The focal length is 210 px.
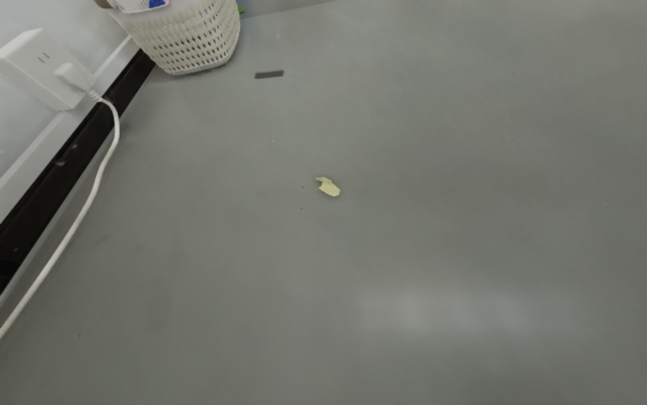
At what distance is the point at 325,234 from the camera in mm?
268

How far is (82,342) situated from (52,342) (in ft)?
0.136

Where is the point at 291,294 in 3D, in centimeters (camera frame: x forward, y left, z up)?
(23.9, 3.5, -10.3)

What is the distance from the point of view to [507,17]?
17.02 inches

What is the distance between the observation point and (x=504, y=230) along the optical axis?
238 millimetres

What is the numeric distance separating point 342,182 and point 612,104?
1.274 feet

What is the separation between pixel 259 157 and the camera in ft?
1.147

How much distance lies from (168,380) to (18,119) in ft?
1.488

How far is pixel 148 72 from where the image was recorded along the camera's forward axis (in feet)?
1.772

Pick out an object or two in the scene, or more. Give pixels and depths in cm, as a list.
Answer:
- basket (137, 18): 40.2 cm

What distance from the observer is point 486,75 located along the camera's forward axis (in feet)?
1.184

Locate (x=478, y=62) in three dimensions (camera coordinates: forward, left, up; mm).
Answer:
(380, -276, 249)

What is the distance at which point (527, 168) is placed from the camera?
26.9 cm

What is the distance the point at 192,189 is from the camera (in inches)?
13.30

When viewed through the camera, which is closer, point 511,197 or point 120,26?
point 511,197

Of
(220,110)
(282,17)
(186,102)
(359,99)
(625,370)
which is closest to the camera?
(625,370)

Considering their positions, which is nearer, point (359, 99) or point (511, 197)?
point (511, 197)

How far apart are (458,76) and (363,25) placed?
0.277 m
